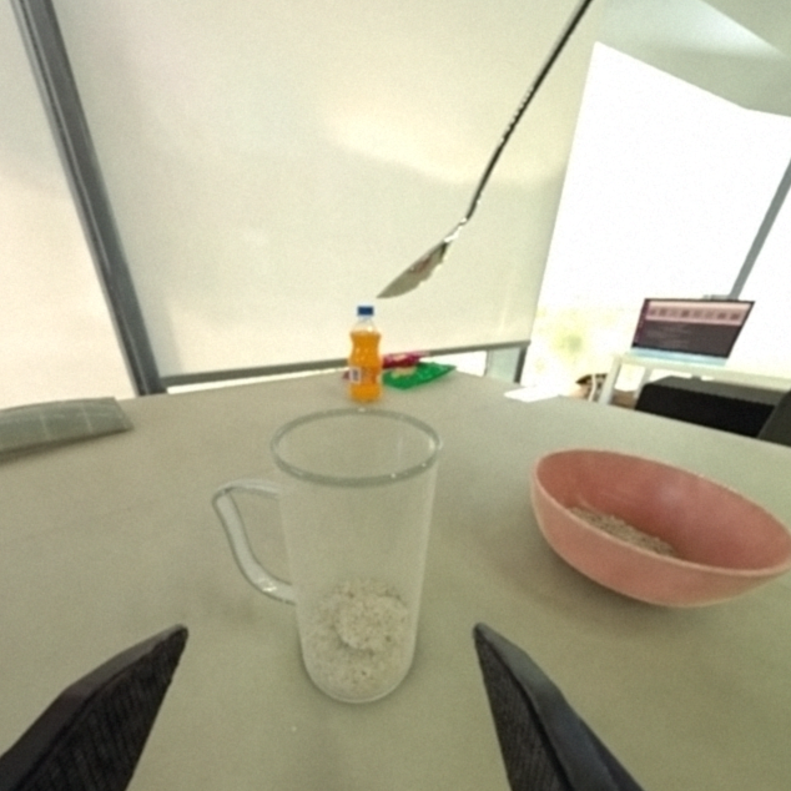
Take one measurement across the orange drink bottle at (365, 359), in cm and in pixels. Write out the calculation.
Actual span ≈ 14.0 cm
Edge pixels: (365, 315), (365, 400)
Span in pixels = 400 − 315 = 85 px
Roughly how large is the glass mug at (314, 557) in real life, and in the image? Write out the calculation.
Actual span ≈ 11.5 cm
Edge pixels: (302, 649), (335, 409)
Span in pixels = √((335 − 302)² + (649 − 409)²) = 242 px
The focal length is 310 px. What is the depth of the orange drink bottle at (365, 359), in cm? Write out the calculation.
Distance from the camera = focal length × actual span / span in pixels = 310 × 14.0 / 85 = 51.1 cm
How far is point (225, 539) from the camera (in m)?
0.246
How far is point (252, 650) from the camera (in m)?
0.170
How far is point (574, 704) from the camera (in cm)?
14.9
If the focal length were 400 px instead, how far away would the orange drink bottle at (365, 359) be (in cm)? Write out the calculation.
Distance from the camera = focal length × actual span / span in pixels = 400 × 14.0 / 85 = 65.9 cm
